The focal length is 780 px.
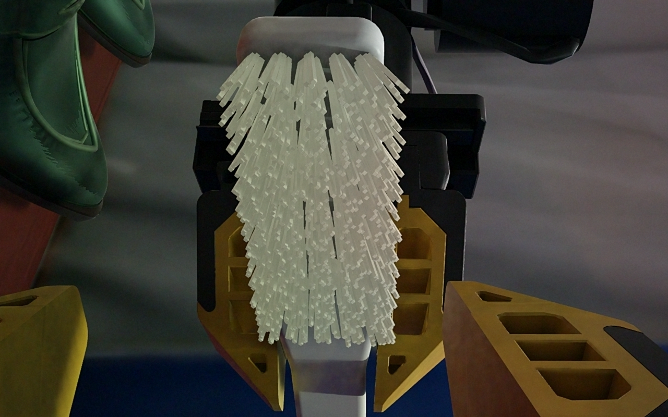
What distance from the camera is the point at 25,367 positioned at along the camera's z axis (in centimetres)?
12.9

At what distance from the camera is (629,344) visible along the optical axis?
0.385 ft

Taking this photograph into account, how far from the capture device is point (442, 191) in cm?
24.4

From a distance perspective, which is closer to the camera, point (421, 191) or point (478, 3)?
point (421, 191)

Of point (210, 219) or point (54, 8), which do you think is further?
point (54, 8)

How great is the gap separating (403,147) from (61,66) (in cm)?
21.0

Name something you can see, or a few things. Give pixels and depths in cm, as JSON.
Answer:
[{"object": "white shoe brush", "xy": [314, 105], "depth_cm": 14.9}]

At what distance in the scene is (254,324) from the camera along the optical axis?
262mm

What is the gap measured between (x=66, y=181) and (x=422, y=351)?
230 mm

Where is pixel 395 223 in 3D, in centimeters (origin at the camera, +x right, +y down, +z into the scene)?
(1.9, 0.5, 24.4)

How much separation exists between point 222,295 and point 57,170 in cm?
18.0

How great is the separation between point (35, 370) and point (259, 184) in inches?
2.31

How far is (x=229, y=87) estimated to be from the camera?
152 mm

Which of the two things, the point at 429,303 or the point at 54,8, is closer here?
the point at 429,303

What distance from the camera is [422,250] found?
0.837 ft

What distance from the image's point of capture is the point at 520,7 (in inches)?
11.87

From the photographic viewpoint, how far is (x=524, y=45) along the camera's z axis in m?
0.316

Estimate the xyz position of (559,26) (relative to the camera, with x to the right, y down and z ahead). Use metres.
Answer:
(0.089, -0.072, 0.306)
